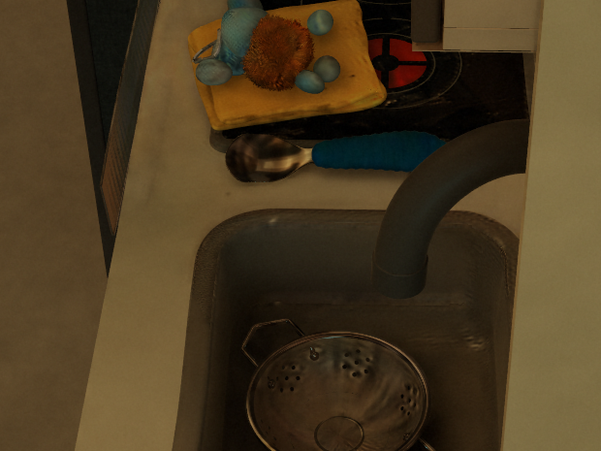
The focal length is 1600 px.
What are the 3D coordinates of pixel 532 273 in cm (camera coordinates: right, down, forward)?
(8.0, 1.6, 55.1)

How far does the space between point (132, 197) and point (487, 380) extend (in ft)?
0.748

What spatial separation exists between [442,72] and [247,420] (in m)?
0.272

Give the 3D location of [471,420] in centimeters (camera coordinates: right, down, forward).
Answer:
(9.5, 10.8, 88.1)

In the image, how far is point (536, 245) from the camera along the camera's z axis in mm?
542

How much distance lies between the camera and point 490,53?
100.3cm

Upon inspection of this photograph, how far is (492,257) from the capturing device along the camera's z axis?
35.06 inches

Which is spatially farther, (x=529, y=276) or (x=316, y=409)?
(x=316, y=409)

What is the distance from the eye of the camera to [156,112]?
3.207 ft

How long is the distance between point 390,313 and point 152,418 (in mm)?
192

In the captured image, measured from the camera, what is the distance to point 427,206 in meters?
0.688

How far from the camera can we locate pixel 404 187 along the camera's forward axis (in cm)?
69.3

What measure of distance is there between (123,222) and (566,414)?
1.223 ft

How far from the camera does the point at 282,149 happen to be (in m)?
0.940

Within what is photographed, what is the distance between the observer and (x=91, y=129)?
1541 millimetres

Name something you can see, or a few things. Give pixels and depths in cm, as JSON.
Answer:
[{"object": "silver strainer", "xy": [324, 431], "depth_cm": 87.6}, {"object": "blue handled metal utensil", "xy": [239, 156], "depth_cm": 93.6}, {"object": "light blue plush toy", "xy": [275, 46], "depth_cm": 95.8}]
